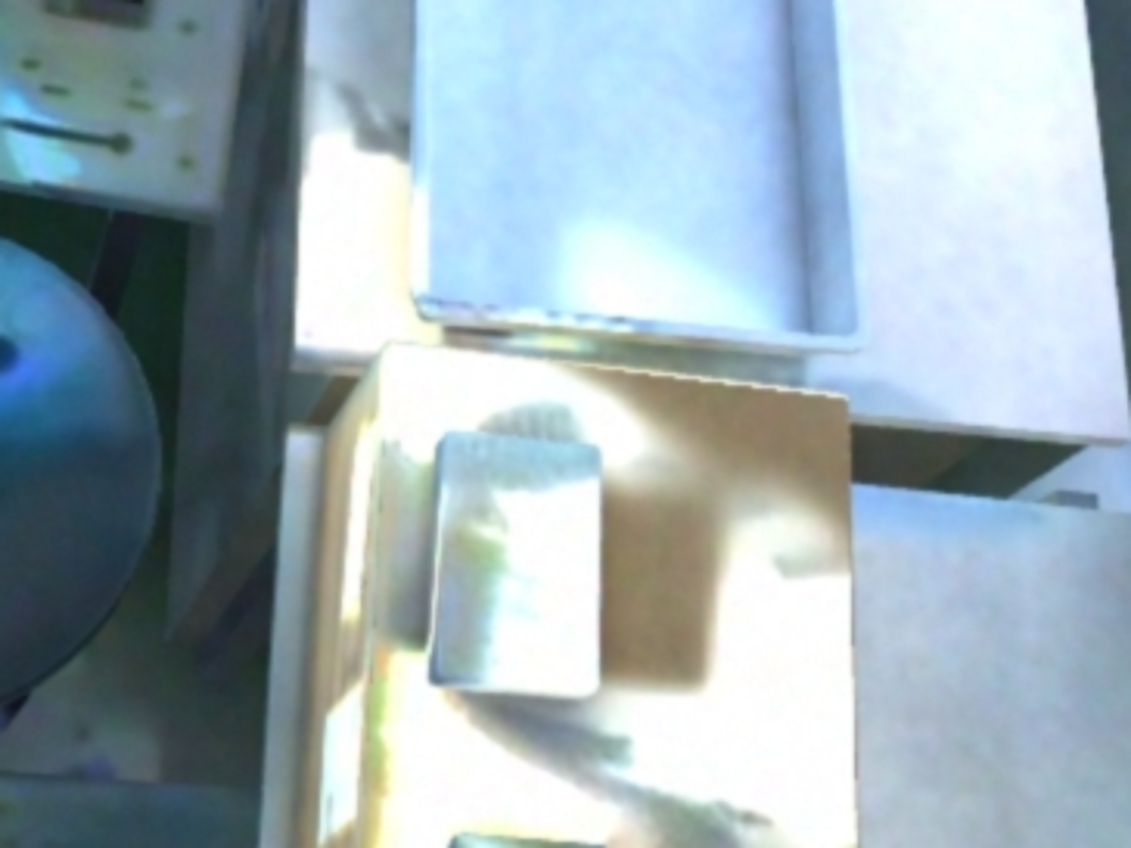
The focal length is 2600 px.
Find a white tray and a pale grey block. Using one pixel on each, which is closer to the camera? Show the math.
White tray: at (585, 35), depth ≈ 175.4 cm
Pale grey block: at (517, 526), depth ≈ 141.4 cm
Depths: 141.4 < 175.4
Closer to the camera: pale grey block
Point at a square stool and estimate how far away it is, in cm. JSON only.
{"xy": [107, 94], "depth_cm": 181.4}
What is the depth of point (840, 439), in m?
1.51
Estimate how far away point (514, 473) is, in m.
1.43
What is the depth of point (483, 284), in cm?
165.8
